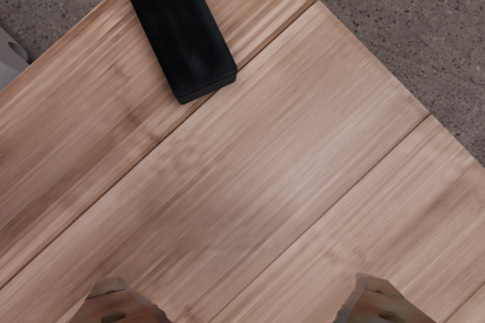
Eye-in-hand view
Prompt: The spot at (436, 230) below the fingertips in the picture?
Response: No.

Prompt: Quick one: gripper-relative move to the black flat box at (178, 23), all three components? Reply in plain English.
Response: 0.048 metres to the left, 0.195 metres up and 0.067 metres forward, gripper frame.

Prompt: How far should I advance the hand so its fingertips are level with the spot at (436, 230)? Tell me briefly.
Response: Roughly 0.094 metres.

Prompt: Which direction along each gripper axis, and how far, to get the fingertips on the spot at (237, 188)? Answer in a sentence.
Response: The TCP reaches the spot at (237, 188) after a tool-frame translation of 0.005 metres to the right, 0.049 metres up and 0.094 metres forward.

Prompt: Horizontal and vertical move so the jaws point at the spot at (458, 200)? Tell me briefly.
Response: Approximately 0.217 metres to the right and 0.037 metres up.

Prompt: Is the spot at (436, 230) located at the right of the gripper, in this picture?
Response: Yes

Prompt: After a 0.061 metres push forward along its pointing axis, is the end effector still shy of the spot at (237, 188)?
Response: Yes

